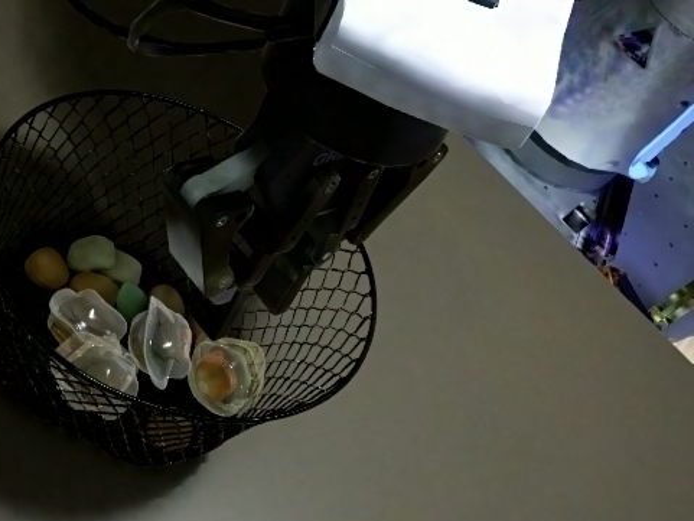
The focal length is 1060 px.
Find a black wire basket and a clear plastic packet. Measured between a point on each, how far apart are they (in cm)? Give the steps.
Black wire basket: at (90, 430), depth ≈ 54.6 cm
Clear plastic packet: at (78, 306), depth ≈ 54.2 cm
Difference in the image plane ≈ 6.4 cm
Depth difference = 54.6 - 54.2 = 0.4 cm
Distance = √(difference in the image plane² + depth difference²) = √(6.4² + 0.4²) = 6.4 cm
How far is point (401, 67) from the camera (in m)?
0.278
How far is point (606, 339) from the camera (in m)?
0.750
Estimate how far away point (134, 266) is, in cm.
59.6
